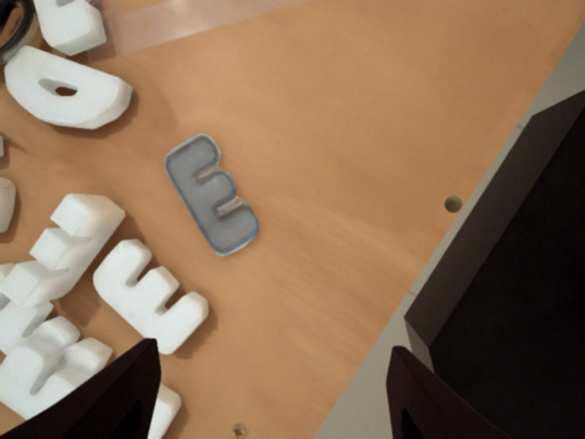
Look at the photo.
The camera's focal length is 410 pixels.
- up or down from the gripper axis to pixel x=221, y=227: down
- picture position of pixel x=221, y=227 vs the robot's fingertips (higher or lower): higher
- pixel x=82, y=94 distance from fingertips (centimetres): 19
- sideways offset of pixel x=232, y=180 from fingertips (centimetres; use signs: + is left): 3
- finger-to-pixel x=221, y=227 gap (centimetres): 14
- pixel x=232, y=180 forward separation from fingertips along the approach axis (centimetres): 14
